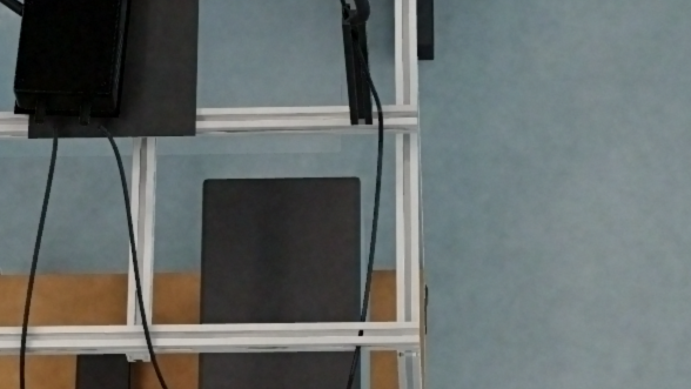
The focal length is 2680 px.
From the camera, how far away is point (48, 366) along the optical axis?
2951 mm

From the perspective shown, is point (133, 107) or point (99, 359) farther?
point (99, 359)

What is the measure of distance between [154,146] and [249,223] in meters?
0.26

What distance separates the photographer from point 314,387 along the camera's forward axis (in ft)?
8.56

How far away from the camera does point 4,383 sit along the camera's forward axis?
2.94 meters

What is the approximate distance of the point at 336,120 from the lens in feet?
7.97

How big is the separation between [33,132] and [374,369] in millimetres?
646

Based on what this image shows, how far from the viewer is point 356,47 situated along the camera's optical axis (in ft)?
7.47

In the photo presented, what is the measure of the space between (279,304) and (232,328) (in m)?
0.30

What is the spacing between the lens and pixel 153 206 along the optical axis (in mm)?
2429

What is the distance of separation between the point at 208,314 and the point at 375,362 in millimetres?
344

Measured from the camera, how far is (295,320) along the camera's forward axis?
2639mm

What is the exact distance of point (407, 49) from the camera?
8.146 ft

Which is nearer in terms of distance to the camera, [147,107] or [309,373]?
[147,107]

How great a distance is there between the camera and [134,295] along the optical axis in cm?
239.0

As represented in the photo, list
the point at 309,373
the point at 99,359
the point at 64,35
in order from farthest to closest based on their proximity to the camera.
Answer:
the point at 99,359 > the point at 309,373 > the point at 64,35

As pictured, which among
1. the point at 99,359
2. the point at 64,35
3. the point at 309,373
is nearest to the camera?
the point at 64,35

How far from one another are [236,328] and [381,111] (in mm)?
231

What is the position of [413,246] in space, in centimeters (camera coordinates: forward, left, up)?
(239.8, -6.0, -4.6)

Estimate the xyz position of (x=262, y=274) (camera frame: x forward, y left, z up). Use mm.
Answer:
(2660, 82, -79)

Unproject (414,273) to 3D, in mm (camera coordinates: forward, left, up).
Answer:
(2387, -61, -70)

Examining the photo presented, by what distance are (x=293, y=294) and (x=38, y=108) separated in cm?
38.3

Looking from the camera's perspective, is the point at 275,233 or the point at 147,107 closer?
the point at 147,107
